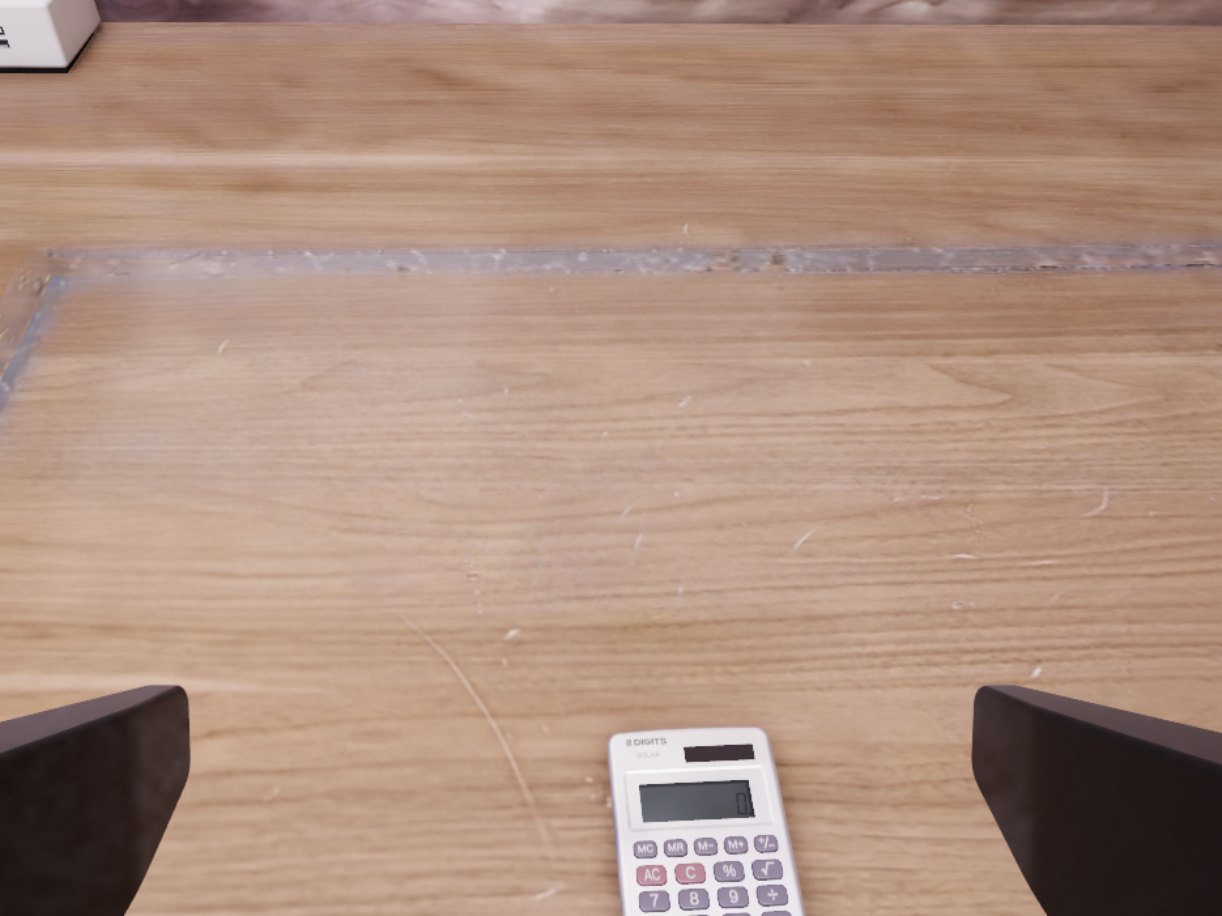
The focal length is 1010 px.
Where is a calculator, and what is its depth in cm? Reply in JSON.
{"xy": [737, 915], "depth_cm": 31.0}
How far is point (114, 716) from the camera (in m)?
0.094
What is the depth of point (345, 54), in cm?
69.3
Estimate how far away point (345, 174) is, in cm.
59.4
